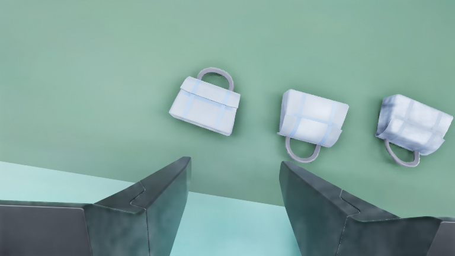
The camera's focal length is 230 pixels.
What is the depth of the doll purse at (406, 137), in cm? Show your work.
True size ≈ 4.7 cm
Endpoints: (396, 162), (421, 103)
Size in pixels = √((421 − 396)² + (162 − 103)²) = 64 px
Distance from the camera = focal length × true size ÷ size in pixels = 230 × 4.7 ÷ 64 = 16.9 cm
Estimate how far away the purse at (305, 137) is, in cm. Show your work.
True size ≈ 5.0 cm
Endpoints: (299, 162), (317, 96)
Size in pixels = √((317 − 299)² + (162 − 96)²) = 68 px
Distance from the camera = focal length × true size ÷ size in pixels = 230 × 5.0 ÷ 68 = 16.9 cm
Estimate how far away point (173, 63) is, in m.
0.18
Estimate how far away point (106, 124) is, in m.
0.17
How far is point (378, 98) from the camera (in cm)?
18.5
